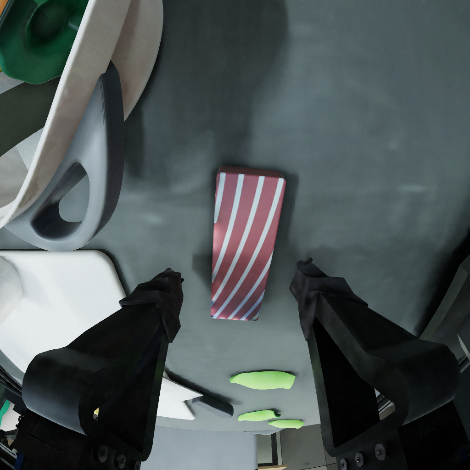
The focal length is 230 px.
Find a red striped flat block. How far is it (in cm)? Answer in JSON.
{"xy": [249, 208], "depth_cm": 8.5}
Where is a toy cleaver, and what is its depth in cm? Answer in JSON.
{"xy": [212, 403], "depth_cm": 18.8}
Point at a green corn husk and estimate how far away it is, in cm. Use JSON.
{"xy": [269, 414], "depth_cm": 22.1}
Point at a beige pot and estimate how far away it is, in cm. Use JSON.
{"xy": [83, 102], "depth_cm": 3.3}
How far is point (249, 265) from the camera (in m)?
0.098
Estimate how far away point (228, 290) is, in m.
0.106
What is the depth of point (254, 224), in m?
0.089
